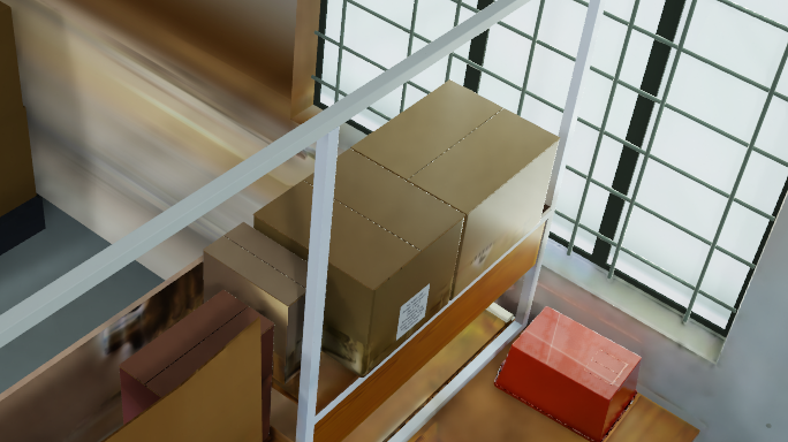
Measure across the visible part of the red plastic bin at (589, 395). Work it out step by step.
True size ≈ 24.4 cm
Opposite edges: (547, 416), (595, 332)
Size in pixels = √((595 - 547)² + (416 - 332)²) = 97 px
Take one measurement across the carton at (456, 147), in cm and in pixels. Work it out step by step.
True size ≈ 39.8 cm
Opposite edges: (422, 97), (519, 240)
Size in pixels = √((519 - 422)² + (240 - 97)²) = 173 px
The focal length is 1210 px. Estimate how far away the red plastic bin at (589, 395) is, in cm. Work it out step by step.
Distance = focal length × true size / size in pixels = 1210 × 24.4 / 97 = 304.4 cm
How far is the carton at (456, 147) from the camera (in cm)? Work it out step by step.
Distance = focal length × true size / size in pixels = 1210 × 39.8 / 173 = 278.4 cm
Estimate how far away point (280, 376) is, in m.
2.425
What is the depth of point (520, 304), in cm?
319.2
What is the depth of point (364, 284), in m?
2.308
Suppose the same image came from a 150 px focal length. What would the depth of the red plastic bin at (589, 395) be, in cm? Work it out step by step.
Distance = focal length × true size / size in pixels = 150 × 24.4 / 97 = 37.7 cm
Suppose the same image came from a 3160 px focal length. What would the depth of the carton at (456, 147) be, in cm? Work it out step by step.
Distance = focal length × true size / size in pixels = 3160 × 39.8 / 173 = 727.0 cm
